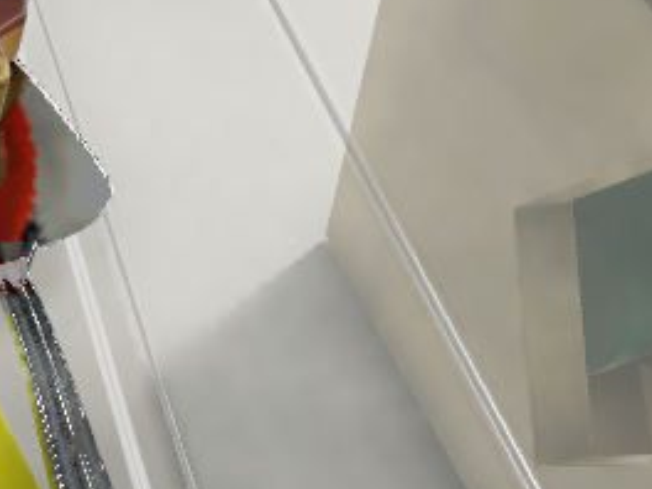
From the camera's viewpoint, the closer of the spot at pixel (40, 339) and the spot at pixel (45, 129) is the spot at pixel (40, 339).
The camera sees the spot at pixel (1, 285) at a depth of 20.4 centimetres.
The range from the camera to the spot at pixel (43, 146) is 23.7 centimetres.
